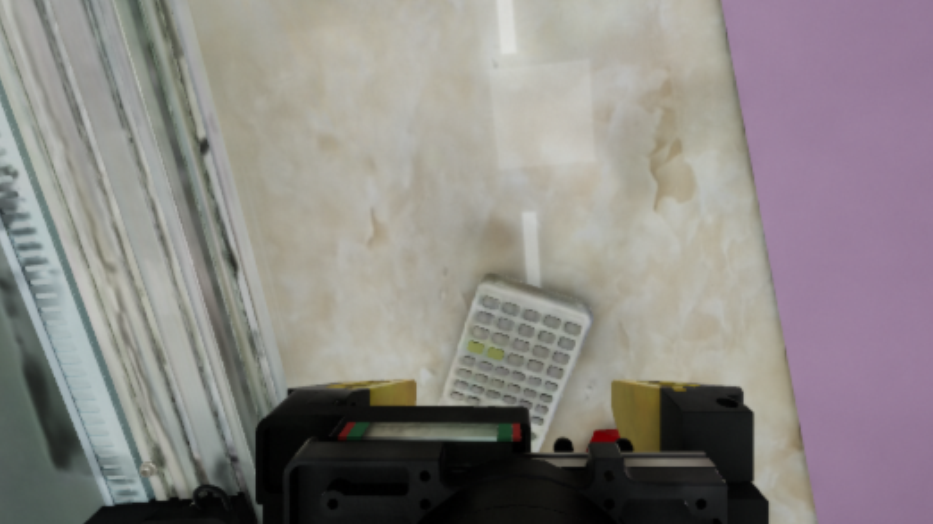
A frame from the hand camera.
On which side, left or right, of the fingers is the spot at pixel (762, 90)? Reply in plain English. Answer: Confirmed: right.
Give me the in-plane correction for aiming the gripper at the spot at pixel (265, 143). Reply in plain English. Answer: Move the gripper 157 millimetres to the left and 125 millimetres up.
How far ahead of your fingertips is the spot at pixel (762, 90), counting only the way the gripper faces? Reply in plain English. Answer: About 50 millimetres along the axis.
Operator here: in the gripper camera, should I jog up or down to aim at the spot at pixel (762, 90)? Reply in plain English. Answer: Camera frame says up.
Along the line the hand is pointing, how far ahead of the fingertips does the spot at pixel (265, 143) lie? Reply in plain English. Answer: 73 millimetres along the approach axis.
